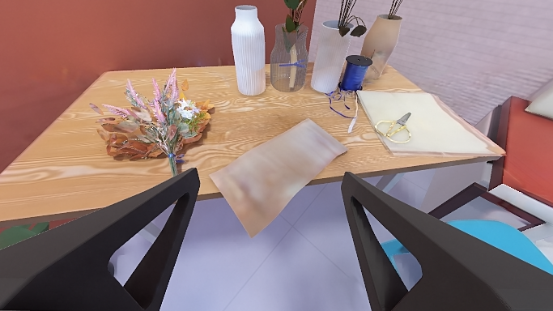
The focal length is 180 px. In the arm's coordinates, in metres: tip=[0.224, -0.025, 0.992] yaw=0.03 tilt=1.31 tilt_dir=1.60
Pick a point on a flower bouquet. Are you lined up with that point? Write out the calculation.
Flower bouquet: pixel (187, 131)
Spot straight below the gripper: (269, 299)
Gap right in the picture ≈ -0.194 m
Gap up in the picture ≈ 0.238 m
Picture right, in the arm's axes = (cos(yaw), sin(yaw)) = (cos(0.03), sin(0.03)) = (1.000, 0.030)
Picture up, in the arm's axes = (-sin(yaw), cos(yaw)) = (-0.030, 1.000)
Move = gap right * picture right + gap up * picture up = -0.194 * (1.000, 0.030) + 0.238 * (-0.030, 1.000) = (-0.201, 0.232) m
New position = tip + move = (0.224, -0.025) + (-0.201, 0.232) = (0.023, 0.207) m
Length of the move = sqrt((-0.201)^2 + 0.232^2) = 0.307 m
Lined up (within 0.02 m)? 0.307 >= 0.02, so no
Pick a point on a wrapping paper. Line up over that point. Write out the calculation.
Wrapping paper: pixel (269, 181)
Spot straight below the gripper: (269, 299)
Gap right in the picture ≈ -0.006 m
Gap up in the picture ≈ 0.147 m
Picture right, in the arm's axes = (cos(yaw), sin(yaw)) = (cos(0.03), sin(0.03)) = (1.000, 0.030)
Picture up, in the arm's axes = (-sin(yaw), cos(yaw)) = (-0.030, 1.000)
Move = gap right * picture right + gap up * picture up = -0.006 * (1.000, 0.030) + 0.147 * (-0.030, 1.000) = (-0.010, 0.147) m
New position = tip + move = (0.224, -0.025) + (-0.010, 0.147) = (0.214, 0.122) m
Length of the move = sqrt((-0.010)^2 + 0.147^2) = 0.147 m
Lined up to begin with (within 0.02 m)? 0.147 >= 0.02, so no
